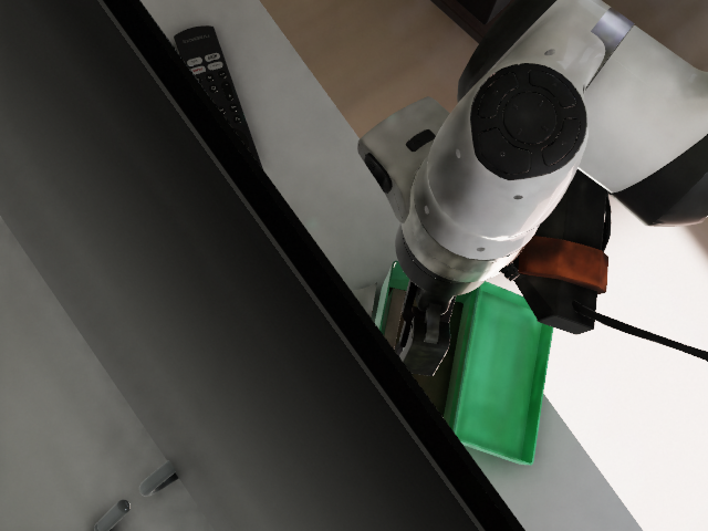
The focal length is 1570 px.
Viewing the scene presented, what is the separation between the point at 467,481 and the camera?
68.5 cm

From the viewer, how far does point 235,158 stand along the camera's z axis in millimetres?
720

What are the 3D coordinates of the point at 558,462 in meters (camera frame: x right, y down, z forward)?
(0.174, 0.168, 1.339)

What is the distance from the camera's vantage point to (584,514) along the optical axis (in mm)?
1328

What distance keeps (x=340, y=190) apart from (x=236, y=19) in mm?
189

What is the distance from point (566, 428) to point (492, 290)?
0.138 meters

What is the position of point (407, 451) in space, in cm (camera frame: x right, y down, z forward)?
(2.4, 8.4, 70.8)

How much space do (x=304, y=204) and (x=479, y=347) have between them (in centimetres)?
20.4

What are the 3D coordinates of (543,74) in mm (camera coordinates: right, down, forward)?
(112, -112, 924)

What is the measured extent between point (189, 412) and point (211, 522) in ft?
0.873

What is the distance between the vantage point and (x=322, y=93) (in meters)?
1.418

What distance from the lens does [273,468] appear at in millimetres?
868

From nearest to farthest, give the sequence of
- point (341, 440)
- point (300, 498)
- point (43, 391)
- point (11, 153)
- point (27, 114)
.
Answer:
1. point (341, 440)
2. point (300, 498)
3. point (27, 114)
4. point (11, 153)
5. point (43, 391)

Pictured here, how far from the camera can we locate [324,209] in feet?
4.538

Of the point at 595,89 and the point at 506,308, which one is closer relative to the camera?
the point at 595,89

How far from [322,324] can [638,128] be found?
0.336 metres

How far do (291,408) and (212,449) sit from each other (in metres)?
0.184

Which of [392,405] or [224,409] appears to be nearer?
[392,405]

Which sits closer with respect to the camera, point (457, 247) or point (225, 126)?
point (225, 126)

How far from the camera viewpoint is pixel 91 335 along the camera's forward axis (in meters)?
1.193

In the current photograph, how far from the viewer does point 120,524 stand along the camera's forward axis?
4.178 ft

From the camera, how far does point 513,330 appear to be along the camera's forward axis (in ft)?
4.392

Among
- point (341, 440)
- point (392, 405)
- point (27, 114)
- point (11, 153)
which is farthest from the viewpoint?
point (11, 153)
